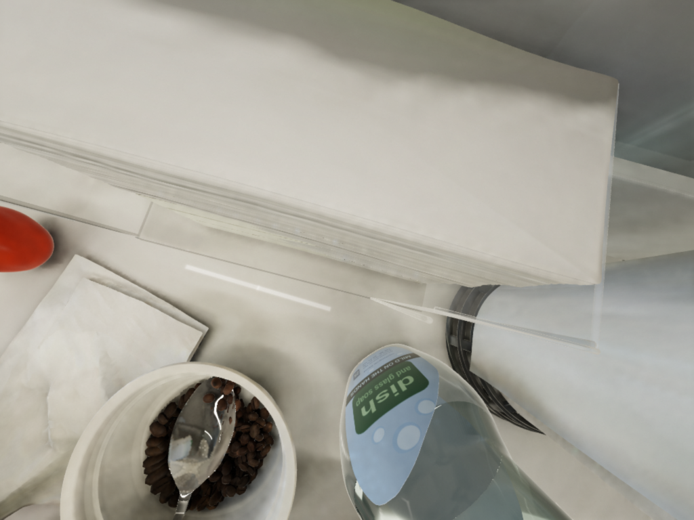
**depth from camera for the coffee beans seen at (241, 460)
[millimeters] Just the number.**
186

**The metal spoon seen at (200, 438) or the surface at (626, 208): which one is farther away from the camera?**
metal spoon seen at (200, 438)

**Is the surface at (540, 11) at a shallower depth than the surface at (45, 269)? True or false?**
true

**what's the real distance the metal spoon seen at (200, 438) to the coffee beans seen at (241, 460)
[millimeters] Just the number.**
41

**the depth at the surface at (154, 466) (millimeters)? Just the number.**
179

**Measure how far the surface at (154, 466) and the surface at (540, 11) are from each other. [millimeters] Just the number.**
375

